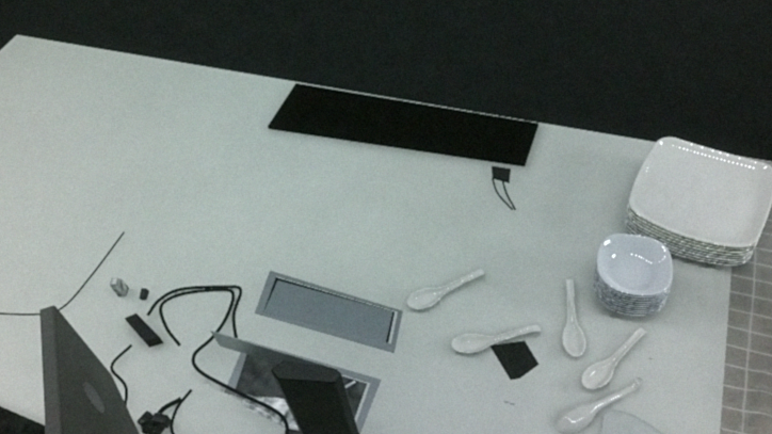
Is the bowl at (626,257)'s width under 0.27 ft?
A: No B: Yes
A
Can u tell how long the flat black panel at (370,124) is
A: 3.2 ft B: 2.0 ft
B
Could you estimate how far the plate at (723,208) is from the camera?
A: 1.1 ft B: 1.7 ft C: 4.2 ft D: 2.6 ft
C
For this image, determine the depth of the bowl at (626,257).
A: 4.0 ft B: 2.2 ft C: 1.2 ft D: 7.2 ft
A
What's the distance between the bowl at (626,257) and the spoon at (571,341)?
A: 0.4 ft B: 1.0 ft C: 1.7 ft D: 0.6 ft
D
